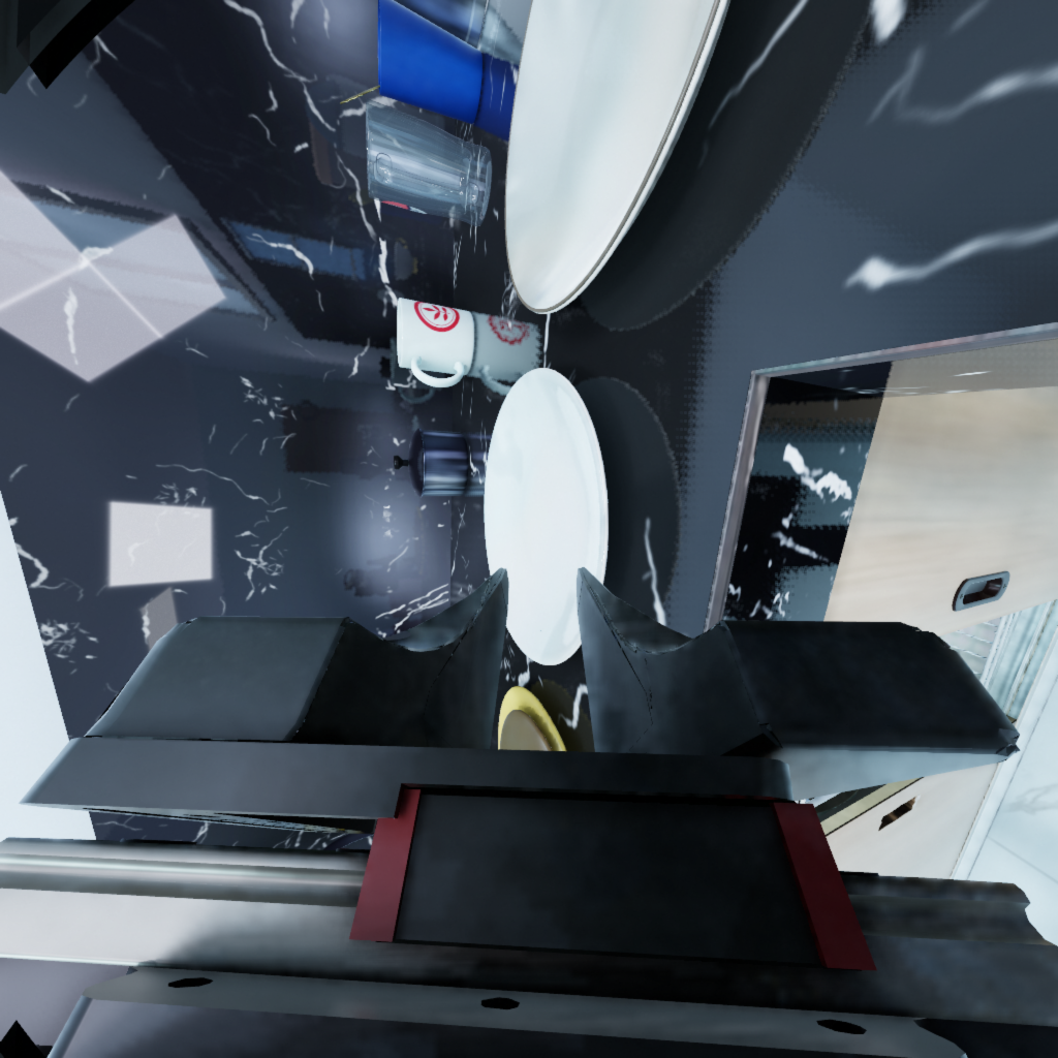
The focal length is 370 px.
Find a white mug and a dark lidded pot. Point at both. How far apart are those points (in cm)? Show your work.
White mug: pixel (421, 328), depth ~ 49.3 cm
Dark lidded pot: pixel (453, 462), depth ~ 56.9 cm
Offset across the image ~ 16.9 cm
Depth offset = 56.9 - 49.3 = 7.6 cm
Straight-line distance = sqrt(offset across the image**2 + depth offset**2) = sqrt(16.9**2 + 7.6**2) = 18.5 cm
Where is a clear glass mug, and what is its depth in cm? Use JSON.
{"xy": [436, 159], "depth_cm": 40.4}
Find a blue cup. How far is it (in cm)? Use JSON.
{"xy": [445, 69], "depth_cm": 43.5}
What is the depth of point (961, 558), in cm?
33.2
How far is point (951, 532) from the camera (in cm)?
31.1
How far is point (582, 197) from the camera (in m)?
0.249
